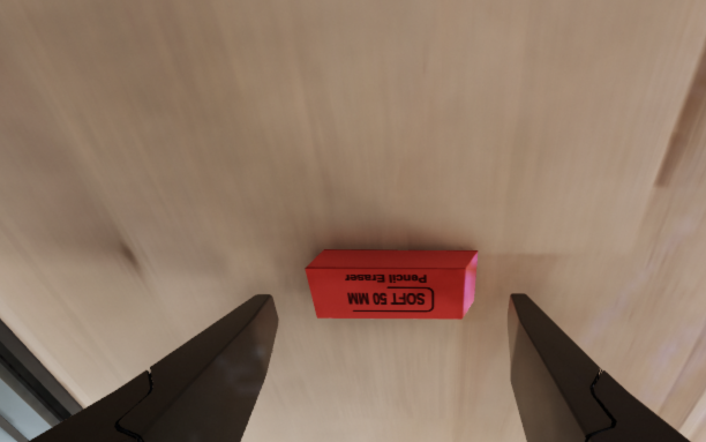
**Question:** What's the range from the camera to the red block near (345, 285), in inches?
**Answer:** 5.2 inches

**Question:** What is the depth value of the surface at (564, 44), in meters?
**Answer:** 0.091 meters

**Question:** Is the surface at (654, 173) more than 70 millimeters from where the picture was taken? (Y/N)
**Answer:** Y

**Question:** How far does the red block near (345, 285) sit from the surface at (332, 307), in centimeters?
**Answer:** 1.0 centimeters

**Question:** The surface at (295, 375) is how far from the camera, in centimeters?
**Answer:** 17.7 centimeters

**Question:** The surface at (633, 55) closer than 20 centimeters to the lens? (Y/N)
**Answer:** Y

